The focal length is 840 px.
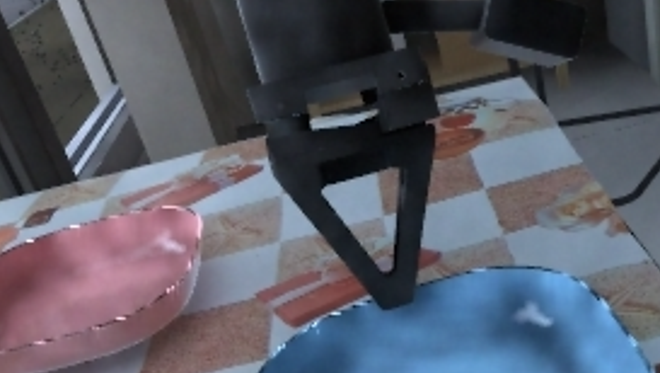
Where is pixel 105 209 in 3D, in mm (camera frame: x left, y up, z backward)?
(161, -18, -656)

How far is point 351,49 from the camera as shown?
1.098ft

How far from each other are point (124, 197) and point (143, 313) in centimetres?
22.8

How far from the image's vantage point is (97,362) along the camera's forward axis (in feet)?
1.540

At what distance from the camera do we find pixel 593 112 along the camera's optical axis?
2.036 meters

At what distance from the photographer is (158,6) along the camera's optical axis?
2.054 meters

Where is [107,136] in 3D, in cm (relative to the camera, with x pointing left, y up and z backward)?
(50.0, 10.9, -207.9)

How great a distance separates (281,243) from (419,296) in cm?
19.1

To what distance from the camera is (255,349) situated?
43.8 centimetres

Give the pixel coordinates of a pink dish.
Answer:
(88,296)

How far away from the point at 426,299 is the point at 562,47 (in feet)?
0.402

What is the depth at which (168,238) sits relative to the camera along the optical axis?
0.568m

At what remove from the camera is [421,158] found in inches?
13.49

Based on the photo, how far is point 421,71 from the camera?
31.3 centimetres

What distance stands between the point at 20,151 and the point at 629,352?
151.9 centimetres
